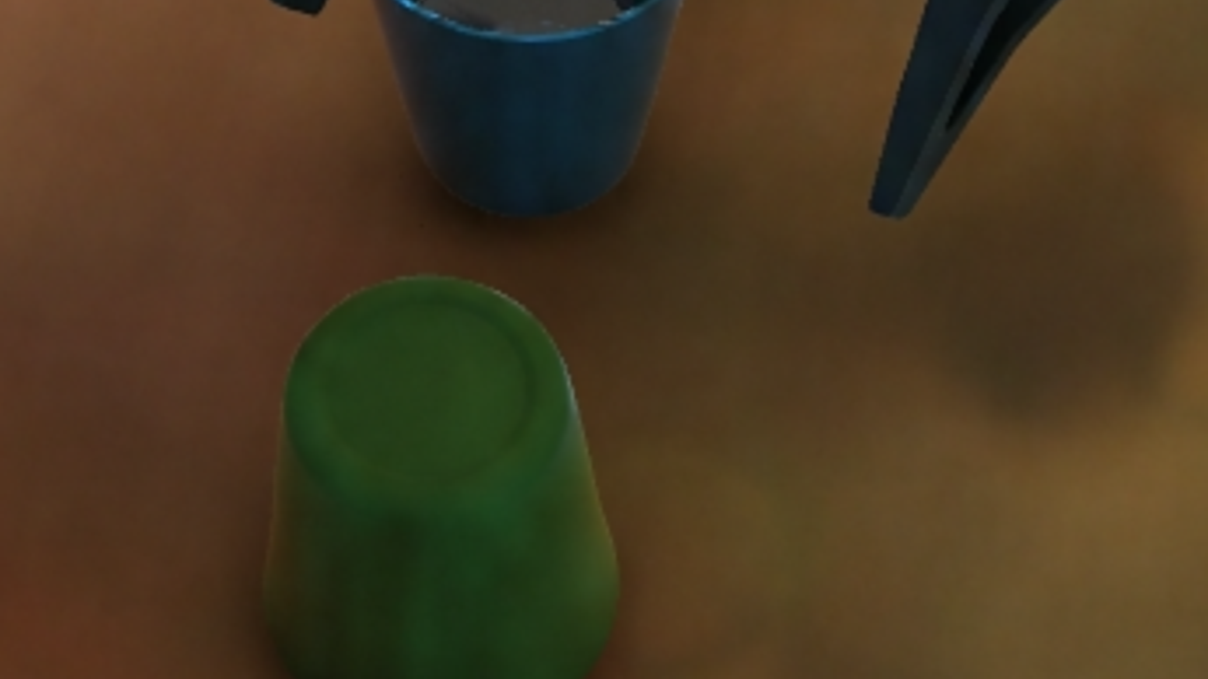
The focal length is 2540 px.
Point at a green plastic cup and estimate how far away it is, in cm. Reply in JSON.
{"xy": [460, 512], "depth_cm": 46.7}
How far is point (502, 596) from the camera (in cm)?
49.3
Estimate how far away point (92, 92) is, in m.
0.602
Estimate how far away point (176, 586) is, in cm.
54.7
